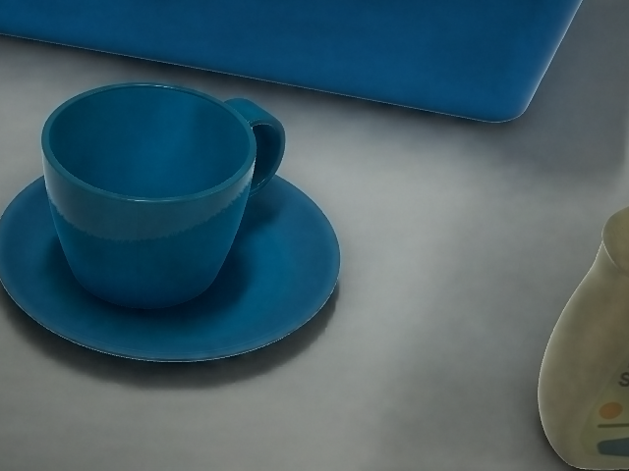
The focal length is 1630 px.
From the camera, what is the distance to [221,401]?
1.419 feet

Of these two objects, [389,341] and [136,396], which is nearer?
[136,396]

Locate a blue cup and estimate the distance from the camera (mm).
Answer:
[163,175], 479 mm

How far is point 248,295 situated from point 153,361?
36 mm

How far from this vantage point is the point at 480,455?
42.5 cm

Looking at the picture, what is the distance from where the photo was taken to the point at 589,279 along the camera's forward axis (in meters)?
0.405

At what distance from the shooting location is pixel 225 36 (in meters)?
0.548

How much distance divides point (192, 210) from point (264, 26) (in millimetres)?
132

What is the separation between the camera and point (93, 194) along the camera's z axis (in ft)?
1.386

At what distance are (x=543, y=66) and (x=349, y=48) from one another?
0.211 feet

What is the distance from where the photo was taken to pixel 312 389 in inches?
17.31

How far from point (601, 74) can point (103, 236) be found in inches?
9.17

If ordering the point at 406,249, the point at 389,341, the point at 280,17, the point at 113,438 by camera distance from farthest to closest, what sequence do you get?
the point at 280,17
the point at 406,249
the point at 389,341
the point at 113,438

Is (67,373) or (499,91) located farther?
(499,91)

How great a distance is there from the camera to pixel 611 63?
596 millimetres

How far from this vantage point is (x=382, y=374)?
1.467ft

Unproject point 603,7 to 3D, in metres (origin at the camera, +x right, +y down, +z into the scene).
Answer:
(0.112, -0.089, 0.630)

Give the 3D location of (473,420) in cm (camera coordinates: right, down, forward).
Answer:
(4.3, 5.0, 43.6)
